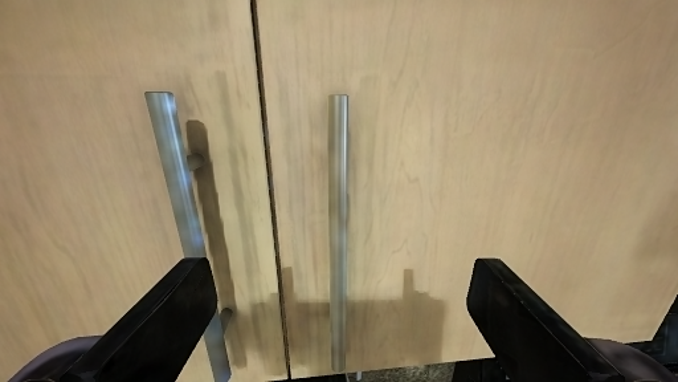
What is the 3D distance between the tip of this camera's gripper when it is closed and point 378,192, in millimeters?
96

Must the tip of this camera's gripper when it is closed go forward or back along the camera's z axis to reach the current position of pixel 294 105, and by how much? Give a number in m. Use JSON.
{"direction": "forward", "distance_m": 0.063}

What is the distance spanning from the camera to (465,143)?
0.175m

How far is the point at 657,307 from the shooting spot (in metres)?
0.256

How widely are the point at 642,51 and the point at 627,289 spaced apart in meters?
0.224

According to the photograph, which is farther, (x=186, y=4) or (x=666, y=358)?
(x=666, y=358)

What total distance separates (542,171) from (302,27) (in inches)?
8.01

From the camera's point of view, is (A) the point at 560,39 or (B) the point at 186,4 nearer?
(B) the point at 186,4

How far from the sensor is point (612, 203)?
0.206 metres

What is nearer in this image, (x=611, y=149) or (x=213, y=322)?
(x=213, y=322)

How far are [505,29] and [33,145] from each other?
0.986 feet

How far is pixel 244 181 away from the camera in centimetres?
16.7

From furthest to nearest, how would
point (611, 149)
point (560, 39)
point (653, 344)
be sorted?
point (653, 344) > point (611, 149) > point (560, 39)

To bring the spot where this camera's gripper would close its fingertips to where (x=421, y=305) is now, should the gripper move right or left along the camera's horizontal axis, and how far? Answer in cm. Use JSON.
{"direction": "right", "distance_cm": 7.5}

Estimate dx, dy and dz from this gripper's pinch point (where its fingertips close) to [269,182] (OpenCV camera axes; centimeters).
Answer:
(-5.1, -3.1, 8.1)

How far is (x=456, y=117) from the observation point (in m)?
0.168

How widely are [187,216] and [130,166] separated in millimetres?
60

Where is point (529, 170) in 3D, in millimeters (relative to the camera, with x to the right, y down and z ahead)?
(148, -16, 188)

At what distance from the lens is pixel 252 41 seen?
0.141 m

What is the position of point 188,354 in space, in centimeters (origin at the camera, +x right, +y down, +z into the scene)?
(-4.2, 4.5, 6.7)

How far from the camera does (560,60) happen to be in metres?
0.163

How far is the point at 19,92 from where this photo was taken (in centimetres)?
13.8

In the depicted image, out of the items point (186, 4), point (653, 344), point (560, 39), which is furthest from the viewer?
point (653, 344)

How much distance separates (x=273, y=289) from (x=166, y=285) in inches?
5.83

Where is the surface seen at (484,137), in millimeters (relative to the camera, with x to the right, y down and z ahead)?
(105, -39, 175)

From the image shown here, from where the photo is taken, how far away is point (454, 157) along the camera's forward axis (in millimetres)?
178

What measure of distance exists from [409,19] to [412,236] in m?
0.150
